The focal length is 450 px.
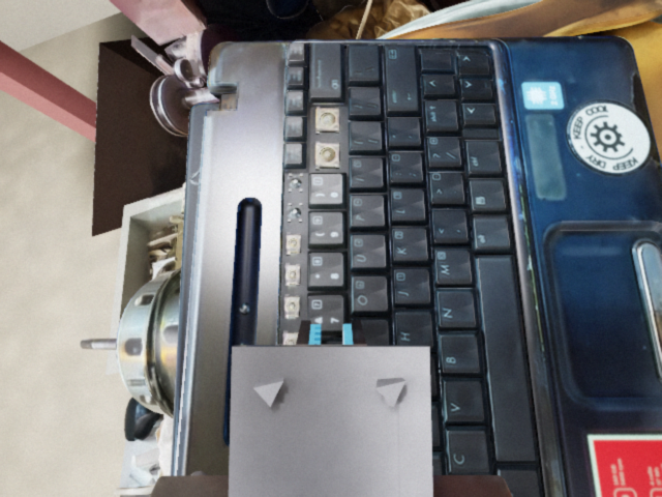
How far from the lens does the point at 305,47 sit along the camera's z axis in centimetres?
22.9

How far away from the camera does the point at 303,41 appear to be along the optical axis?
0.763 feet

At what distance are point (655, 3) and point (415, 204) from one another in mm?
186

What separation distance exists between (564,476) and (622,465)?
24mm

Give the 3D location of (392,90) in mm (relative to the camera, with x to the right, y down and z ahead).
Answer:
(30, -78, 222)

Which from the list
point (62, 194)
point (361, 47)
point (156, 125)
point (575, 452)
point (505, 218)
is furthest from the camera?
point (62, 194)

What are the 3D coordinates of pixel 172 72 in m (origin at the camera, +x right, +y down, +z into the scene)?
(-0.259, -0.285, 0.731)

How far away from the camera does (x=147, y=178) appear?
1003mm

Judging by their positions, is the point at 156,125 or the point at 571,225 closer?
the point at 571,225

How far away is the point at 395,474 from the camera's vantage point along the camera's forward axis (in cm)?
5.9

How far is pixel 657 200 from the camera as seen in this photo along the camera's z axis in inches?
8.19

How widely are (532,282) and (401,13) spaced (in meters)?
0.75

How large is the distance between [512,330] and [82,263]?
1311mm

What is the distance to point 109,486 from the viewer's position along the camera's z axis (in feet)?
3.31

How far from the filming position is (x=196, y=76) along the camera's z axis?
0.69 m

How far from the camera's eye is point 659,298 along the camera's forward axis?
0.20m

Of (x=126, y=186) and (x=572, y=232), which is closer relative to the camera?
(x=572, y=232)
